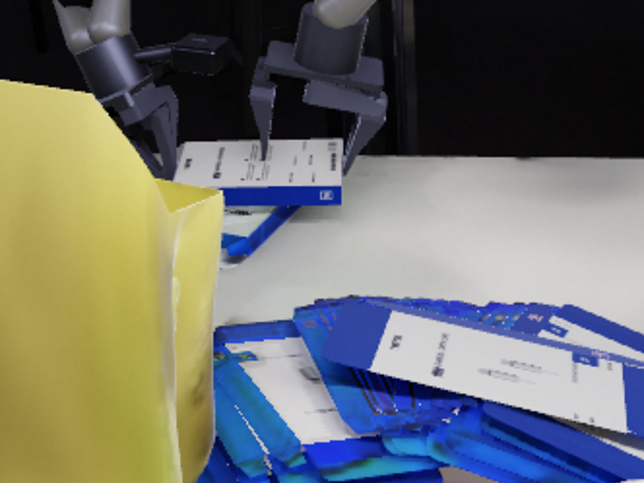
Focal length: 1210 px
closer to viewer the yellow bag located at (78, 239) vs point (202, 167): The yellow bag located at (78, 239)
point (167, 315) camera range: 61.5 cm
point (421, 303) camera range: 89.9 cm
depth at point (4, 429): 64.7 cm
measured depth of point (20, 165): 59.9 cm
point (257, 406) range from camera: 75.5 cm
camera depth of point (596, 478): 71.2 cm
